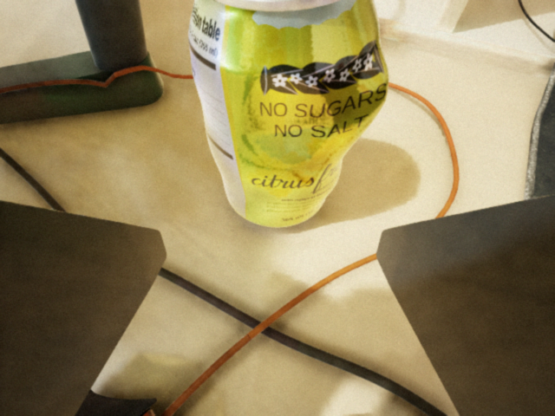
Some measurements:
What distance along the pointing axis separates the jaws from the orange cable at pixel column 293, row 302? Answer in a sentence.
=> Along the gripper's pointing direction, the orange cable at pixel column 293, row 302 lies ahead of the fingertips by 1.7 centimeters.
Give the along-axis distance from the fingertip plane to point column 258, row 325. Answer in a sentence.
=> Projected onto the approach axis, the distance from the fingertips to point column 258, row 325 comes to 0.6 centimeters.
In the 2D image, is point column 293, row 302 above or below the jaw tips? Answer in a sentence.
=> Point column 293, row 302 appears below the jaw tips in the 2D image.
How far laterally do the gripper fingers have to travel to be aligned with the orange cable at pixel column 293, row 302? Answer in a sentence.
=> Seen from the wrist camera, the orange cable at pixel column 293, row 302 is offset from the fingertips by 1.0 centimeters right.
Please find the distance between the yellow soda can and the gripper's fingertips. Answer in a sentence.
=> The Euclidean distance from the gripper fingertips to the yellow soda can is 4.7 centimeters.
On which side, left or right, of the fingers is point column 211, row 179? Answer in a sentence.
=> To bring the tool in line with point column 211, row 179, nudge it left.
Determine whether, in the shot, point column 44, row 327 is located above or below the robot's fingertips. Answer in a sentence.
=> In the shot, point column 44, row 327 is below the robot's fingertips.
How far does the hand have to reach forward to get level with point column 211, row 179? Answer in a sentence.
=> Counting only the direction the gripper points, point column 211, row 179 is ahead of the jaw tips by 9.8 centimeters.
